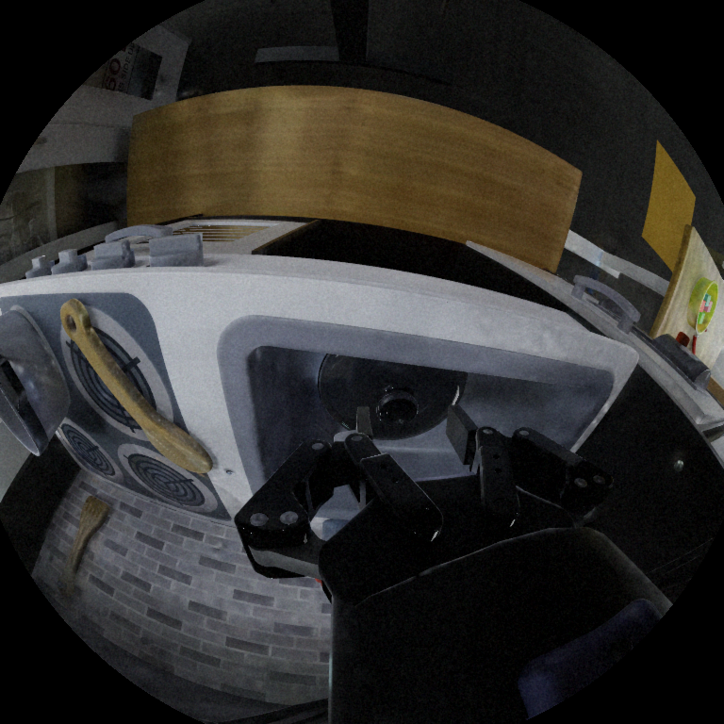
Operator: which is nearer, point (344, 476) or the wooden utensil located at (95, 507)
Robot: Of point (344, 476) and the wooden utensil located at (95, 507), the shallower in depth is point (344, 476).
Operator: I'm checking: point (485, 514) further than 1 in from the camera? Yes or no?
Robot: yes
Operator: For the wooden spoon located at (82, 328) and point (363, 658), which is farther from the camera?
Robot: Of the pair the wooden spoon located at (82, 328) and point (363, 658), the one farther out is the wooden spoon located at (82, 328).
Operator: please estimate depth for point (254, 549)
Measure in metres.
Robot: The distance between the lens and point (254, 549) is 0.064 m.
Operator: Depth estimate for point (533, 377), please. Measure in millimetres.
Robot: The camera is separated from point (533, 377) by 128 mm.
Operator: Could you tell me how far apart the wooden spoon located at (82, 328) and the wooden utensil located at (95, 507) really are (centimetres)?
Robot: A string stretched from the wooden spoon located at (82, 328) to the wooden utensil located at (95, 507) would measure 28.3 cm.
